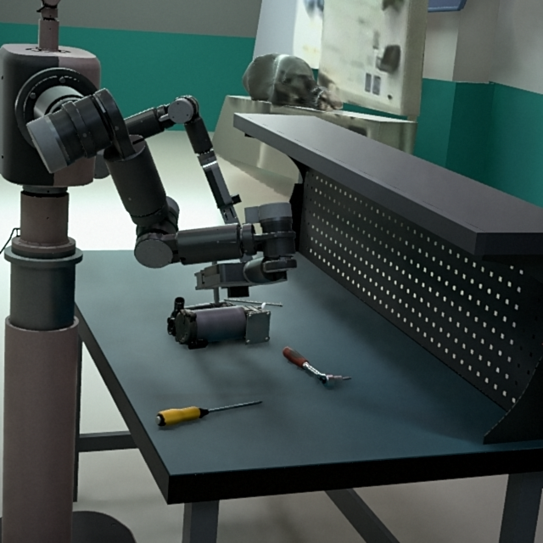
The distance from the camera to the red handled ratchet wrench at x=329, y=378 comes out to 2.28 m.
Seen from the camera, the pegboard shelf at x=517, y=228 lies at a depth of 1.96 m.
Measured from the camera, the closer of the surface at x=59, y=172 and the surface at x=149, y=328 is the surface at x=59, y=172.
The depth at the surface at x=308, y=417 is 2.13 m.
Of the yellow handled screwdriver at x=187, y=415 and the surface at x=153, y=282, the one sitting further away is the surface at x=153, y=282.
